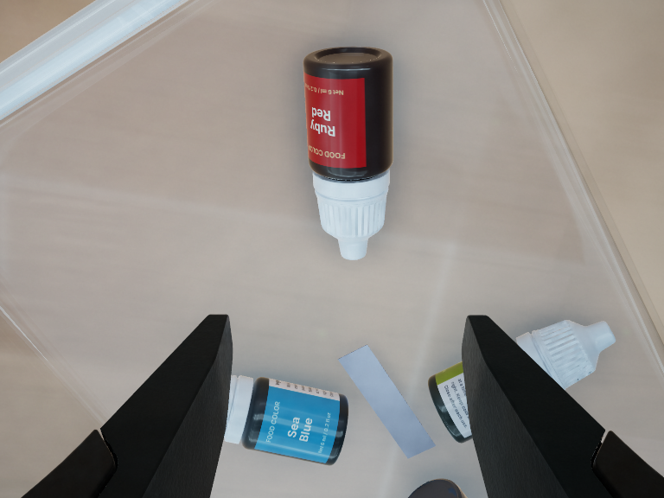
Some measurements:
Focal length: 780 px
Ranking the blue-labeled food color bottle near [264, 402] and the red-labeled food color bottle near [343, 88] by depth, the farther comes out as the blue-labeled food color bottle.
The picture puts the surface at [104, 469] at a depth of 92 mm.
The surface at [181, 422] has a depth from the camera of 102 mm.
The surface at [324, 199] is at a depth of 171 mm.
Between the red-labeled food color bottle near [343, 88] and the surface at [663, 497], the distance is 98 mm.
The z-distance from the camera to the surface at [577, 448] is 97 mm.
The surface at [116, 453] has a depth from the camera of 96 mm.
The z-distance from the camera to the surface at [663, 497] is 87 mm.
